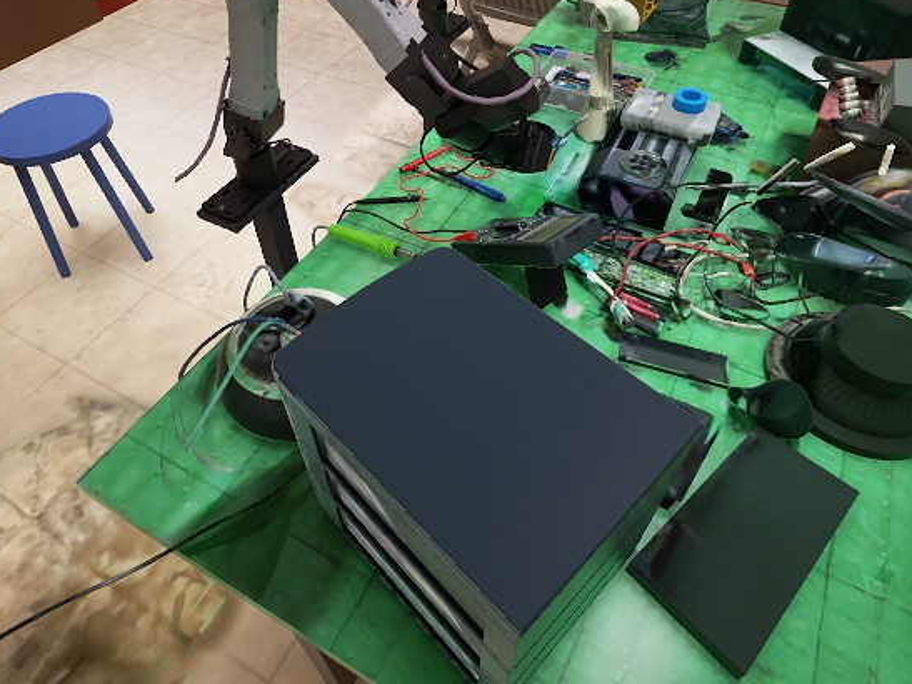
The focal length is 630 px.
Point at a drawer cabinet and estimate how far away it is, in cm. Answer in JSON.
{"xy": [481, 452], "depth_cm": 43.5}
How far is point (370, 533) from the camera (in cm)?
55.8
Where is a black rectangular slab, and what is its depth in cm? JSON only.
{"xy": [731, 524], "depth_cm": 62.0}
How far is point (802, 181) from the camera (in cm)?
94.1
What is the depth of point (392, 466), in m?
0.429
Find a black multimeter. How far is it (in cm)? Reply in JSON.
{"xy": [556, 239], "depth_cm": 72.9}
